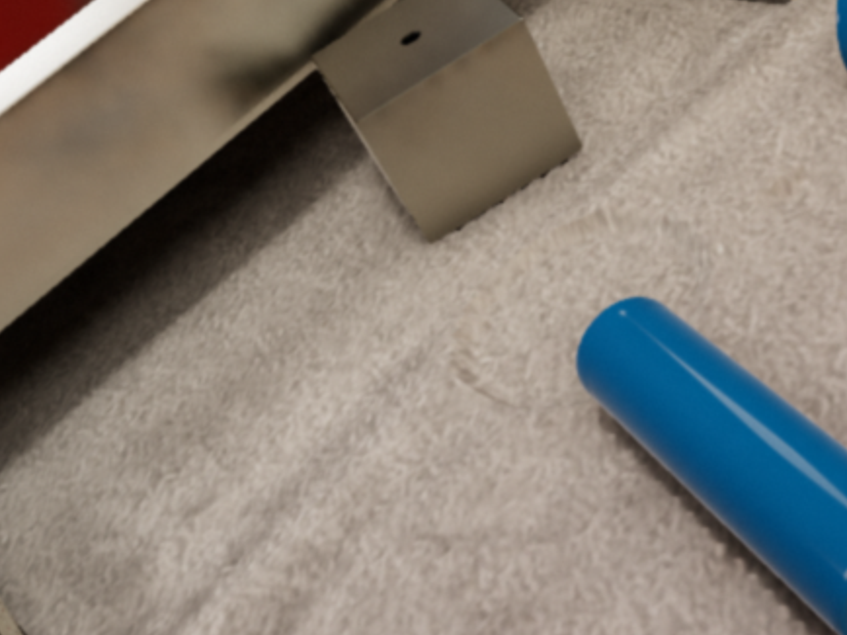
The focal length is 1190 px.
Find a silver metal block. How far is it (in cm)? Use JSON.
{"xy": [500, 127], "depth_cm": 23.7}
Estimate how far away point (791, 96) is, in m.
0.230
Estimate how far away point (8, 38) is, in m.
0.235
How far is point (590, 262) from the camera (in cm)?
22.7
